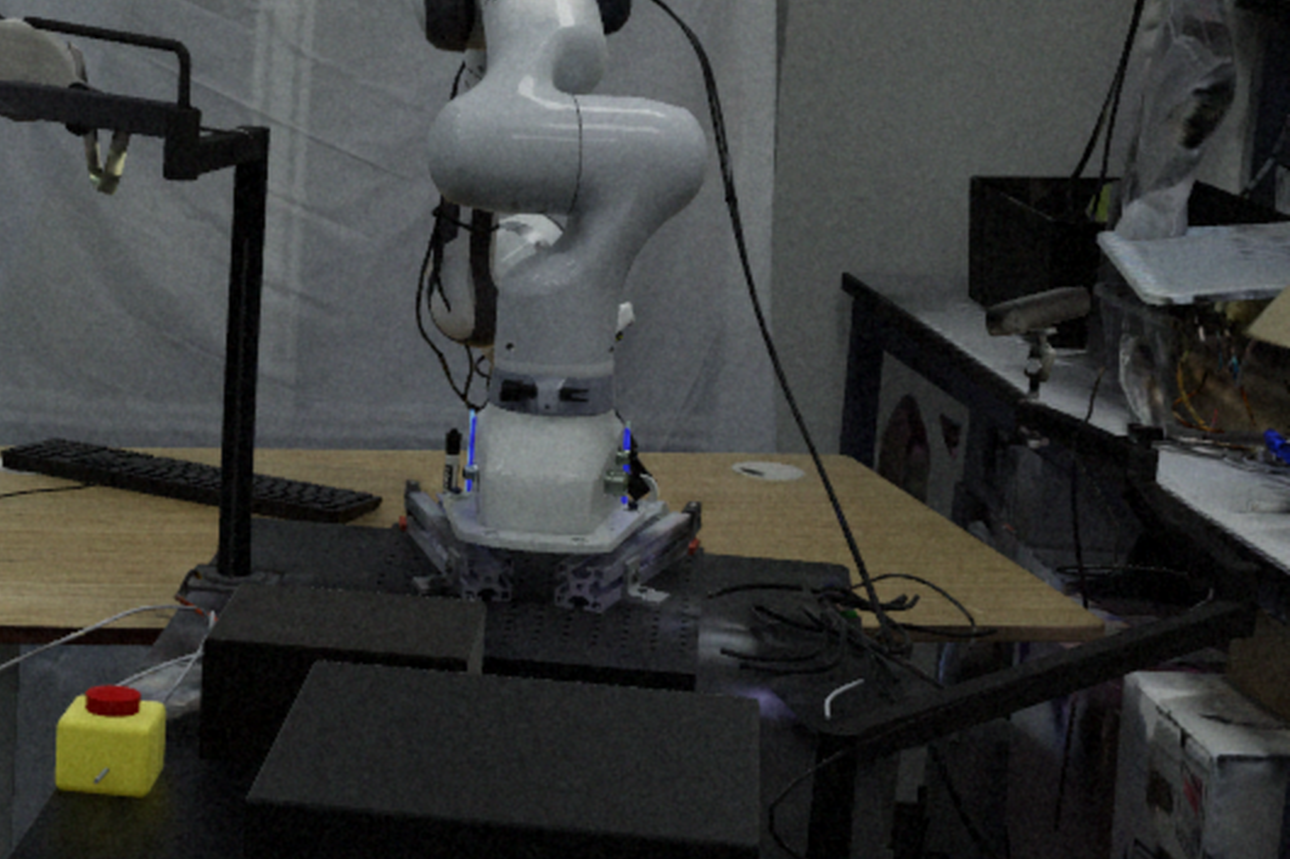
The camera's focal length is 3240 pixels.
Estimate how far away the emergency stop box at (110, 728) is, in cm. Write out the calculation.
Real size ≈ 7.7 cm
Edges: (105, 792), (115, 686)
Size in the image = √((115 − 105)² + (792 − 686)²) = 106 px
Depth = focal length × real size / size in the image = 3240 × 7.7 / 106 = 235.4 cm
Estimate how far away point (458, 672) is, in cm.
239.4
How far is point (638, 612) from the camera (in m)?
2.887
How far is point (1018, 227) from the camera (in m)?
4.498
